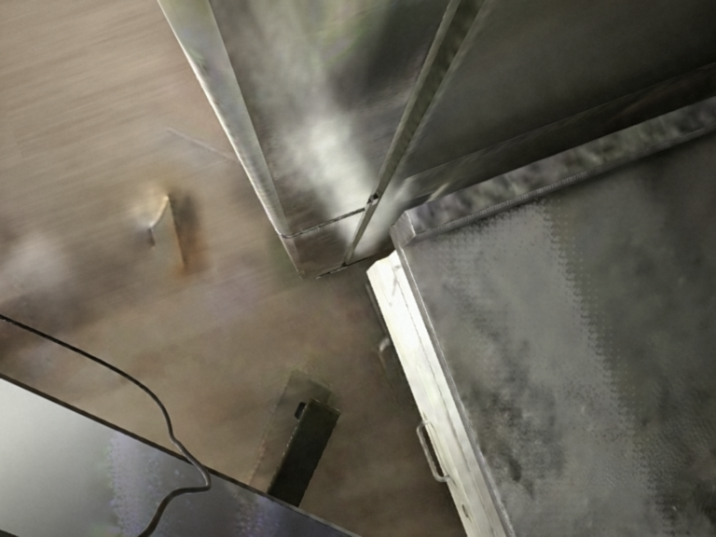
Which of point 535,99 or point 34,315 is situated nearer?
point 535,99

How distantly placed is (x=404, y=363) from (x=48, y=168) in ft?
2.693

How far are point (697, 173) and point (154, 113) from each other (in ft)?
3.741

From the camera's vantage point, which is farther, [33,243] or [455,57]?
[33,243]

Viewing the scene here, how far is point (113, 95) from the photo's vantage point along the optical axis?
152.2cm

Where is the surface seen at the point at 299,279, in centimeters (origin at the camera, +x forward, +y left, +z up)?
(151.7, 11.9, -2.2)

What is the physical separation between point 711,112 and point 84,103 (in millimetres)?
1275

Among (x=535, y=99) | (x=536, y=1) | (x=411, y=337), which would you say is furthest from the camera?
(x=411, y=337)

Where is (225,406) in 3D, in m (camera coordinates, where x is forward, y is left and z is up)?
(1.492, 0.267, -0.277)

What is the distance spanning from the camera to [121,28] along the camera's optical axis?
60.31 inches

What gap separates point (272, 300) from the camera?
59.49 inches

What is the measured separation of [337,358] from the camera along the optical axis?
151.0cm

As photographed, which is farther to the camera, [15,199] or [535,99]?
[15,199]

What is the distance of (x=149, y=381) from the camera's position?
1487mm

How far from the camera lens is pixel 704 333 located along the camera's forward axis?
0.670m

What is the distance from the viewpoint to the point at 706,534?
0.658 m

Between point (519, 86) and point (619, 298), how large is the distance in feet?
1.128

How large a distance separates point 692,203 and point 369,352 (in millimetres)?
913

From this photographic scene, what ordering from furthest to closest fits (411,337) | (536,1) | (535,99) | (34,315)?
(34,315)
(411,337)
(535,99)
(536,1)

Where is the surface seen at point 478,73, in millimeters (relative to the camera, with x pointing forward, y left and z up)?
(323, -53, 85)

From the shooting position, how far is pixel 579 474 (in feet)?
2.152

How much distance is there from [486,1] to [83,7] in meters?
1.502

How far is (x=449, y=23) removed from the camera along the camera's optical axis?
0.864 feet
